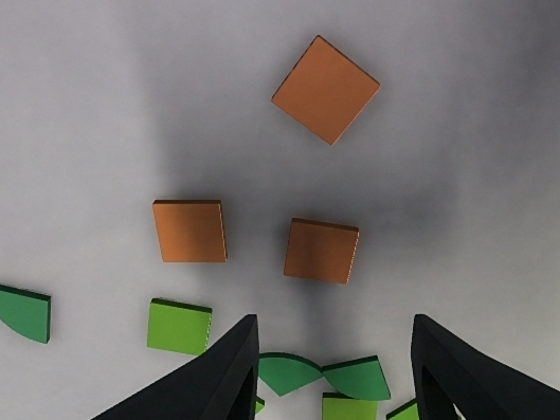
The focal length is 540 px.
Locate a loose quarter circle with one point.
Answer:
[363,378]

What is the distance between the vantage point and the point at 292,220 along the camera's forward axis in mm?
205

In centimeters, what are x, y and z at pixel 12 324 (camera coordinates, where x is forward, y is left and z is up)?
(23.9, 11.6, -5.0)

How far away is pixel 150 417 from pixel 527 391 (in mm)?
63

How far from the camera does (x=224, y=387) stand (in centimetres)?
10.1

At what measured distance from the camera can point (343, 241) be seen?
0.21 metres

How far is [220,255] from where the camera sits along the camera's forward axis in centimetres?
21.3

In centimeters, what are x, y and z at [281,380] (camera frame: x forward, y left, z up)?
(24.4, -0.1, -7.8)

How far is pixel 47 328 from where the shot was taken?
0.24 metres

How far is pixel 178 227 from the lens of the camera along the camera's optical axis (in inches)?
8.22

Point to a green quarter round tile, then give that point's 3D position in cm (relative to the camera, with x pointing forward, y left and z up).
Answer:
(24, 317), at (23.7, 10.9, -4.7)

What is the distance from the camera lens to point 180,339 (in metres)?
0.24

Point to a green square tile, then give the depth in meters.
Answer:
(180, 320), 0.231 meters

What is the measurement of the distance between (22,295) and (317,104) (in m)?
0.15

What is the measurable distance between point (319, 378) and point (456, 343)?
0.14 m

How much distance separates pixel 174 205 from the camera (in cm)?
20.4
